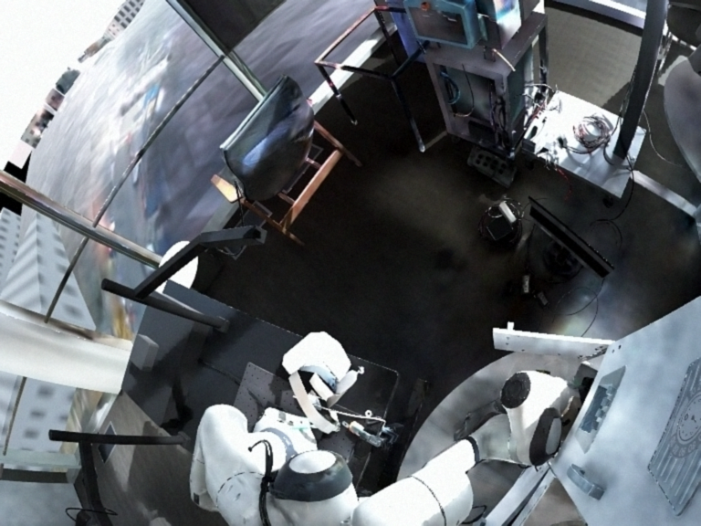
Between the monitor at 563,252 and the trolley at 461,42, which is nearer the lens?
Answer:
trolley
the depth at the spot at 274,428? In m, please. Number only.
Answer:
0.86
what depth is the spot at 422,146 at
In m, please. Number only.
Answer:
2.14
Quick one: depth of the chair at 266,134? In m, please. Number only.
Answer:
1.59
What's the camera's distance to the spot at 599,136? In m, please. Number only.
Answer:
1.55
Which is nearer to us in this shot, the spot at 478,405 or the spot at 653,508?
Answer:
spot at 653,508
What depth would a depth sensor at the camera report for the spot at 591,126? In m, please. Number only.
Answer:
1.60
